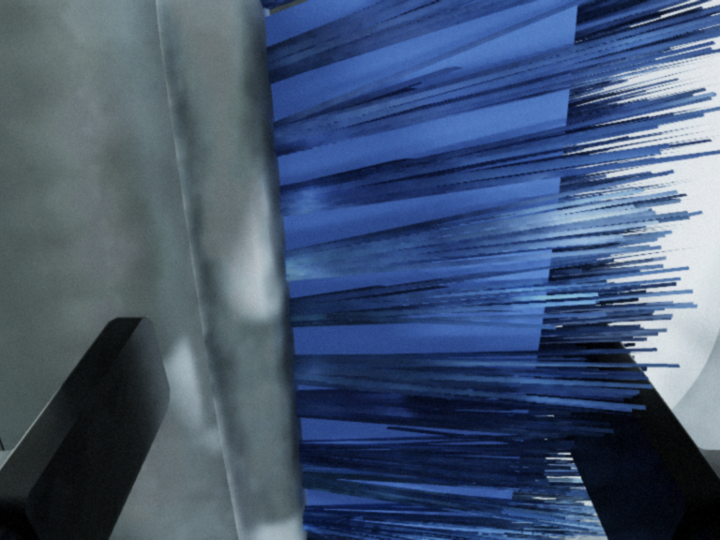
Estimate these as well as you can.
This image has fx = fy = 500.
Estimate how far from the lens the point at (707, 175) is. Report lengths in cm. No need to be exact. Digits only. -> 10
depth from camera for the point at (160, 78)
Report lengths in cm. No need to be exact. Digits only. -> 9
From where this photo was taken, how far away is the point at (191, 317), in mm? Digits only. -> 117
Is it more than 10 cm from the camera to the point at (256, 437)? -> No.
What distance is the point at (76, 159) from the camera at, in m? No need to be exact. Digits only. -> 0.09
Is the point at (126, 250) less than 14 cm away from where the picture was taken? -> Yes.
